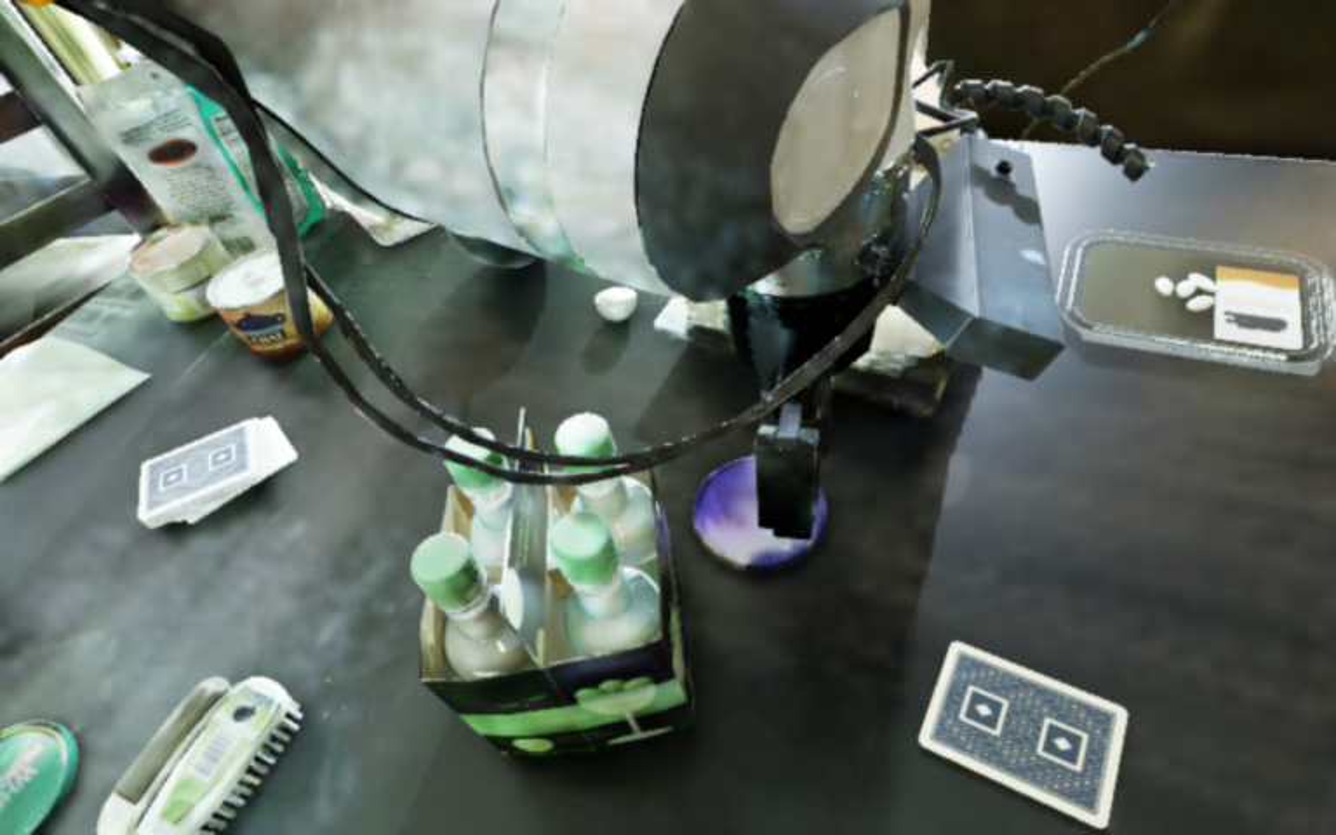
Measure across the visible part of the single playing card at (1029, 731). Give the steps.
Real size: about 6.3 cm
Edge pixels: (1008, 786), (1051, 678)
Apparent size = sqrt((1051 - 1008)^2 + (786 - 678)^2) = 116 px
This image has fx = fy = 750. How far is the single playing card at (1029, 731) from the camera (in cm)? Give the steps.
Distance = focal length * real size / apparent size = 750 * 6.3 / 116 = 40.7 cm
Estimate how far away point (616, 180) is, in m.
0.167
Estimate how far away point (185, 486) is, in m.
0.570
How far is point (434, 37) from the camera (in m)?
0.183
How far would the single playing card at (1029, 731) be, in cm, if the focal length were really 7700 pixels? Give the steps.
Distance = focal length * real size / apparent size = 7700 * 6.3 / 116 = 418.2 cm
